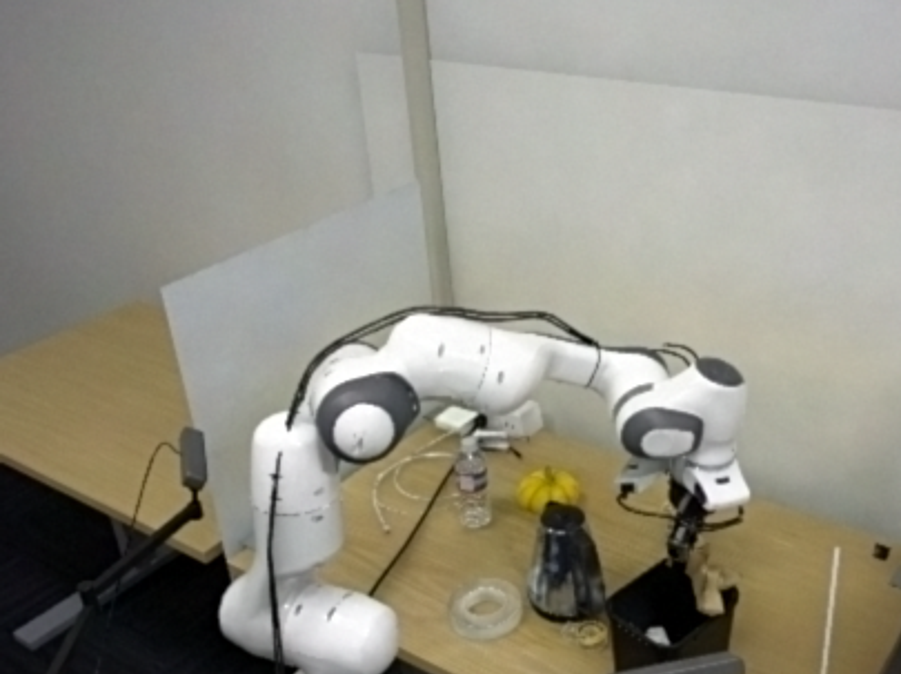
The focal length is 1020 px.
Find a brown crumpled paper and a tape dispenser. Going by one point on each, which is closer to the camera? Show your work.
Brown crumpled paper: pixel (704, 590), depth ≈ 149.0 cm
Tape dispenser: pixel (590, 641), depth ≈ 171.6 cm
Comparison: 149.0 < 171.6
Closer to the camera: brown crumpled paper
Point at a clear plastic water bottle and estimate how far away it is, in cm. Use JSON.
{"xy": [468, 483], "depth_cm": 198.0}
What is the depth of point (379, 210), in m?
2.13
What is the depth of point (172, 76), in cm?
263.8
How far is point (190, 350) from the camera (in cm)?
181.1
